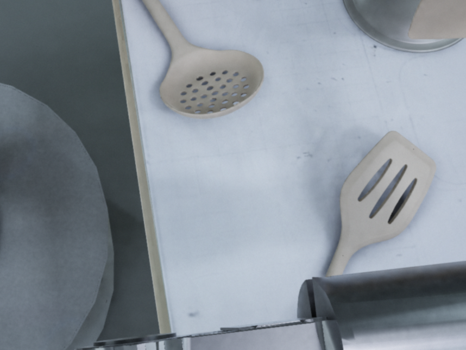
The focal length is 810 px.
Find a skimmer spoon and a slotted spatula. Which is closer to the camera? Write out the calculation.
Skimmer spoon: pixel (193, 67), depth ≈ 84.5 cm
Slotted spatula: pixel (379, 229), depth ≈ 76.1 cm
Comparison: 76.1 < 84.5
Closer to the camera: slotted spatula
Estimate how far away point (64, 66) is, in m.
1.568
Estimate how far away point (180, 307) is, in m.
0.749
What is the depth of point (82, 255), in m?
1.140
